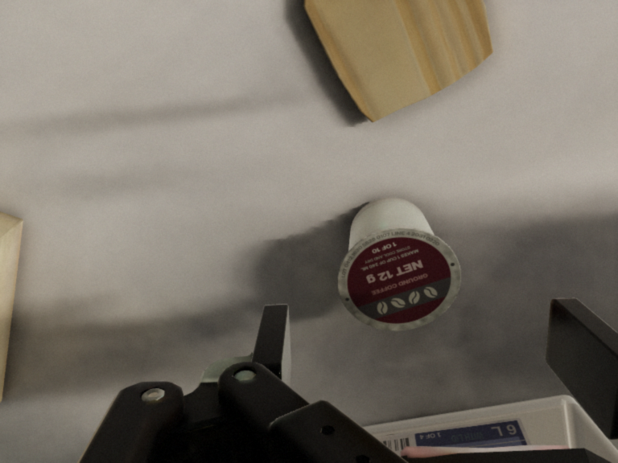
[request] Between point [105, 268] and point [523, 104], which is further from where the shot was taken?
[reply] point [105, 268]
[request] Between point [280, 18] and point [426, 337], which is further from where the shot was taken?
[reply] point [426, 337]
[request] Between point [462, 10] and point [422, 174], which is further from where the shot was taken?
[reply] point [422, 174]
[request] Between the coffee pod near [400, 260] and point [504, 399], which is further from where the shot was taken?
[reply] point [504, 399]
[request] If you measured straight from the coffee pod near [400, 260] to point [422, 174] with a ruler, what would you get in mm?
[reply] 51 millimeters
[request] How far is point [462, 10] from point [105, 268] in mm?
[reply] 205 millimeters
